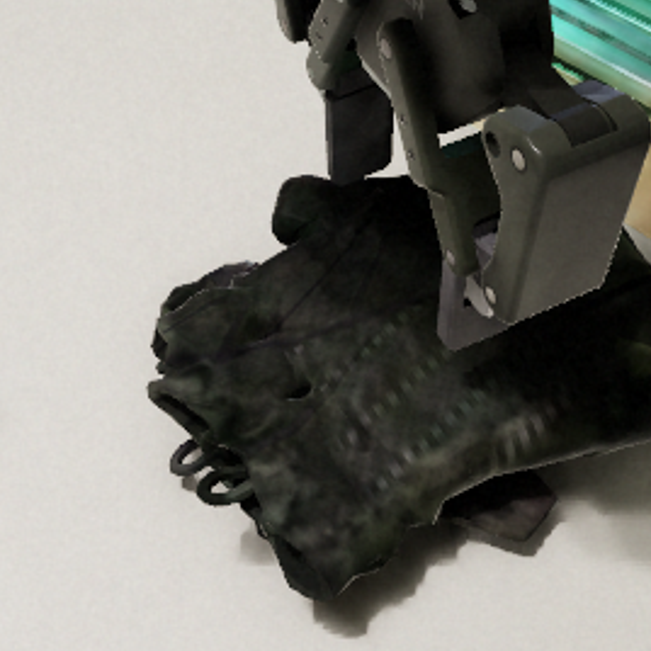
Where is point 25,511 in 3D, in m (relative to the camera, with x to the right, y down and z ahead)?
(-0.097, 0.059, 0.347)

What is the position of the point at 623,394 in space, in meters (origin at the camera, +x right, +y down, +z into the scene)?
(0.087, 0.019, 0.318)

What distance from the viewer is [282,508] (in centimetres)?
31.0

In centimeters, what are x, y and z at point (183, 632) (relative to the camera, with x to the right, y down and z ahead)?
(-4.2, 8.9, 32.3)

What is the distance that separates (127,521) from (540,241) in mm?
180

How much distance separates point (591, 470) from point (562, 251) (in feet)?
0.462

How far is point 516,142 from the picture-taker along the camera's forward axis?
0.211 m

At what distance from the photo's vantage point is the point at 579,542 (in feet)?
1.117

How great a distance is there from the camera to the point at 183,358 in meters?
0.335

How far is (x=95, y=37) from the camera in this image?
497 mm

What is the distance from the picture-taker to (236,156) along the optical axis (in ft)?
1.461

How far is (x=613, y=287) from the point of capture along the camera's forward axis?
331 millimetres

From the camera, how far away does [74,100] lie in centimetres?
46.9

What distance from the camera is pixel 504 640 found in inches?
12.70
